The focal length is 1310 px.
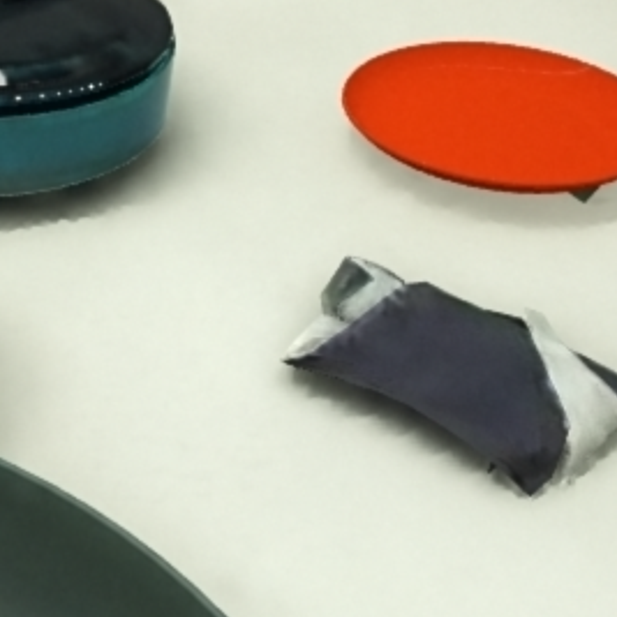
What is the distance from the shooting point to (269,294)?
33.3 cm

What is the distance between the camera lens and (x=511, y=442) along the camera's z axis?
0.937 feet

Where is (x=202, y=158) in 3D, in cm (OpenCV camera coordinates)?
(-3.1, -4.3, 38.9)

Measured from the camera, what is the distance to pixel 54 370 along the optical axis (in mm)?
298

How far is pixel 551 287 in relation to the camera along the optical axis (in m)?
0.349

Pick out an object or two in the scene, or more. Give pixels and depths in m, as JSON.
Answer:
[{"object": "dark crumpled rectangle", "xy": [516, 428], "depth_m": 0.289}, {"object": "red plate", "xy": [454, 93], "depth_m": 0.429}]

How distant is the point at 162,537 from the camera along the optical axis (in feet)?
0.843

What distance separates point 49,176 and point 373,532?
14.6 cm

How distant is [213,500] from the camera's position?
26.8 cm

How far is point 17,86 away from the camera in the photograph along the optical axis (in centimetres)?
34.2

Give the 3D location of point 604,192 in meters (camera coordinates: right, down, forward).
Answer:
(0.085, -0.033, 0.395)

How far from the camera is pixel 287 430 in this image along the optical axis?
289 millimetres
